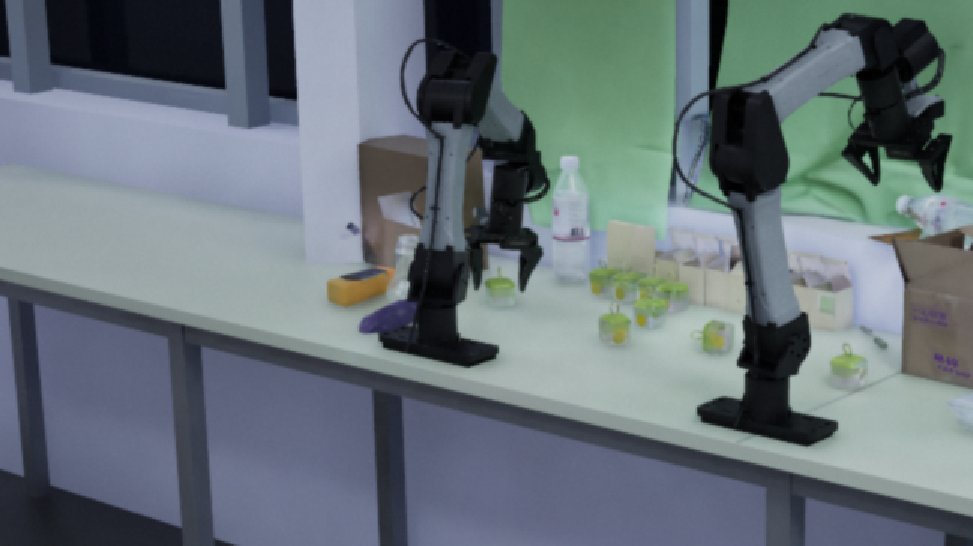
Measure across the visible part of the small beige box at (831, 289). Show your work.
True span ≈ 11.7 cm
Edge pixels: (831, 258), (831, 331)
Span in pixels = 331 - 258 = 73 px
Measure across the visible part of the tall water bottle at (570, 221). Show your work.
True span ≈ 19.3 cm
Edge pixels: (569, 169), (572, 281)
Span in pixels = sqrt((572 - 569)^2 + (281 - 169)^2) = 112 px
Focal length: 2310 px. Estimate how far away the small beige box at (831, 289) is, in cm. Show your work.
Depth = focal length * true span / span in pixels = 2310 * 11.7 / 73 = 370.2 cm
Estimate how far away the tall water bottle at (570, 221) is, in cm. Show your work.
Depth = focal length * true span / span in pixels = 2310 * 19.3 / 112 = 398.1 cm
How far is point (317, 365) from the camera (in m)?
3.716
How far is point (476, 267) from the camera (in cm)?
379.3
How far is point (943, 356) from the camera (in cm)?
338.3
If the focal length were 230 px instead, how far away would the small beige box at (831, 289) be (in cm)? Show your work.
Depth = focal length * true span / span in pixels = 230 * 11.7 / 73 = 36.9 cm
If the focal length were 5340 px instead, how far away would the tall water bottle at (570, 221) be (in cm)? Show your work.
Depth = focal length * true span / span in pixels = 5340 * 19.3 / 112 = 920.2 cm
